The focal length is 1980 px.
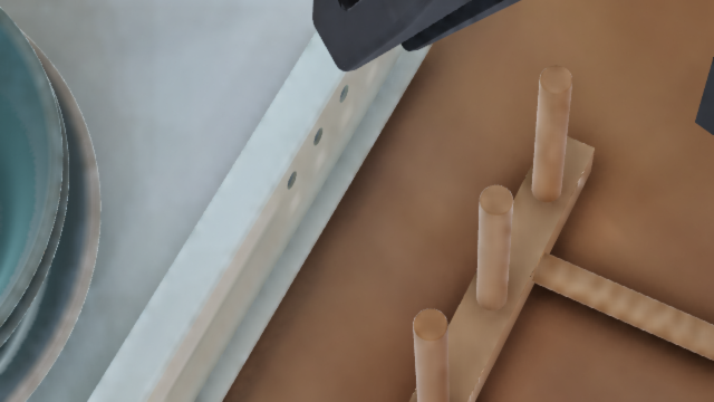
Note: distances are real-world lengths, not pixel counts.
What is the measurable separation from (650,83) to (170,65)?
0.153 m

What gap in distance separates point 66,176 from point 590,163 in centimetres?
16.6

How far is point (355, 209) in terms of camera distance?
0.613m

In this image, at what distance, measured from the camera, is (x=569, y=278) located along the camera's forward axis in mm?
586

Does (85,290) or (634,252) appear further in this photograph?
(634,252)

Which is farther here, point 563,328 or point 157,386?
point 563,328

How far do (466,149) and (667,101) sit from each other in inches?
2.58

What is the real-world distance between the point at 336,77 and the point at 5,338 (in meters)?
0.125

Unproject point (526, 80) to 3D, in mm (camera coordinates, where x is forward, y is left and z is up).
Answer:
(630, -54, 38)

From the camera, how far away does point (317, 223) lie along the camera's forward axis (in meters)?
0.605

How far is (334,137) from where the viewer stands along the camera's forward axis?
0.599 metres

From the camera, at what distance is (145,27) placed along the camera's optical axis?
0.637m

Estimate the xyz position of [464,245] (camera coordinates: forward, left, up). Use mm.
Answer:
(606, -33, -13)

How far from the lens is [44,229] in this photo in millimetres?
519

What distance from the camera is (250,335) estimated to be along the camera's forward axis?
1.936 feet

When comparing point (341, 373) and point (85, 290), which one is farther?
point (341, 373)

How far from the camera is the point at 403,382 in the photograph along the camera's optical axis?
0.588 meters
